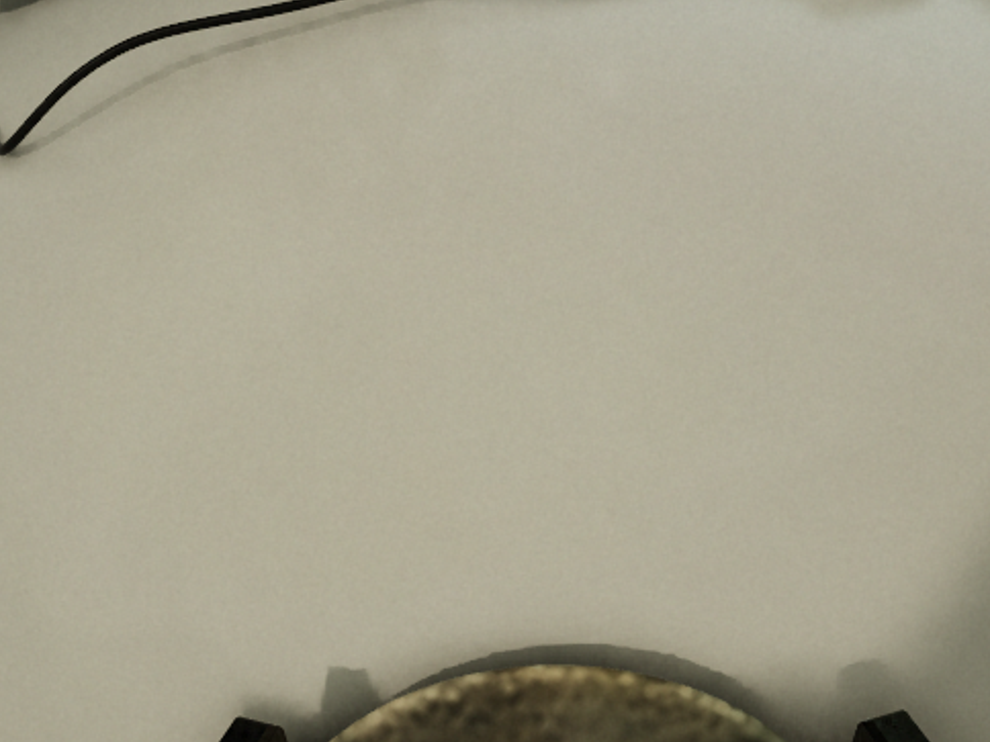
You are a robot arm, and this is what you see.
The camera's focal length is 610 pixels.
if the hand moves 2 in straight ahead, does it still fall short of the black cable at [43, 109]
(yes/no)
yes

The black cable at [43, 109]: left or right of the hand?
left

